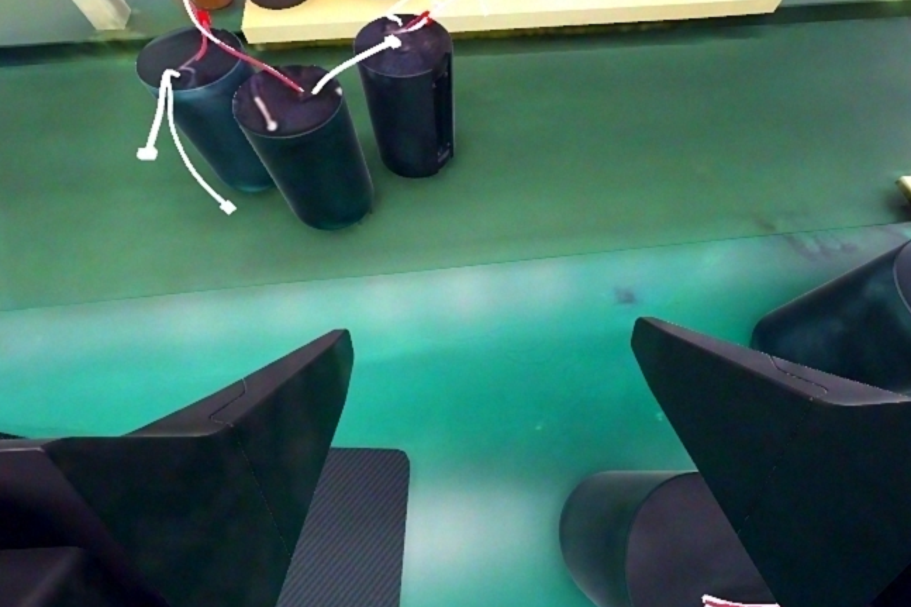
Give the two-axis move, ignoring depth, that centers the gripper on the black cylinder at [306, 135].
For a straight-on approach to the black cylinder at [306, 135], shift the end effector 11 centimeters left and 5 centimeters up.

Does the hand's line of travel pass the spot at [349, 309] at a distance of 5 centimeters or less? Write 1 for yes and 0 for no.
0

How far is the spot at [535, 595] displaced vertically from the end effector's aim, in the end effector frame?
To line the gripper up with the spot at [535, 595] in its own frame, it must move 19 centimeters down.

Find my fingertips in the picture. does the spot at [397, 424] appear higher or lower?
The spot at [397, 424] is lower in the picture.

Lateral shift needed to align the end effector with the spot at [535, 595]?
Compared with the fingertips, the spot at [535, 595] sits off to the side by 3 centimeters right.

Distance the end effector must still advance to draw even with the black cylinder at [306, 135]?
Along where the gripper points, the separation between its tips and the black cylinder at [306, 135] is 18 centimeters.

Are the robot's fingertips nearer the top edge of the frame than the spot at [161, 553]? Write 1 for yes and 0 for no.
1.

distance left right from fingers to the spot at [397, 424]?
In the left-right direction, the spot at [397, 424] is displaced from the claw by 5 centimeters left.

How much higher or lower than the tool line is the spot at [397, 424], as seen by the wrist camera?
Viewed through the wrist-mounted camera, the spot at [397, 424] is displaced vertically from the gripper's boresight by 12 centimeters down.

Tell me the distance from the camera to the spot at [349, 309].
From where the picture was taken, the spot at [349, 309] is about 28 centimeters away.

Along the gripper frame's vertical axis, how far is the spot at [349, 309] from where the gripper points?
In the gripper's frame, the vertical correction needed to align with the spot at [349, 309] is 7 centimeters down.

